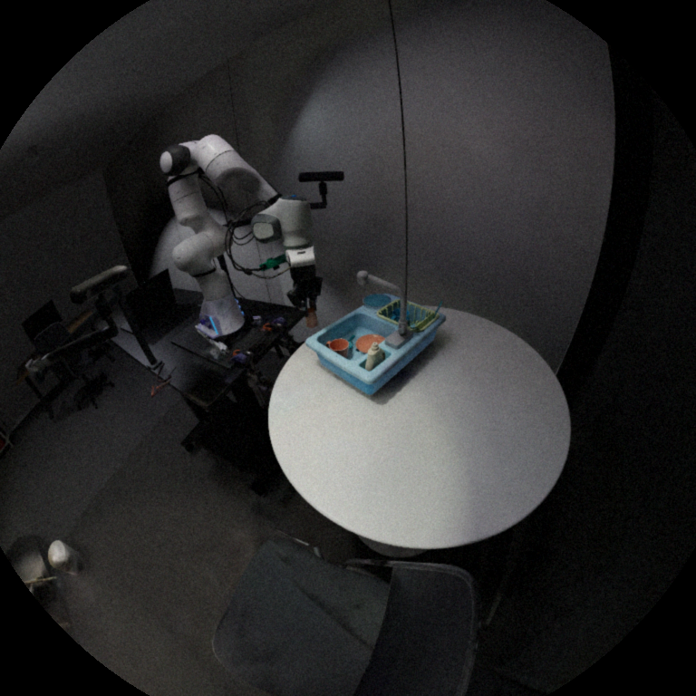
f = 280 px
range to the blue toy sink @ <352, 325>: 927 mm
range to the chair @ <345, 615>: 482 mm
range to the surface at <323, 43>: 808 mm
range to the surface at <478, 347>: 873 mm
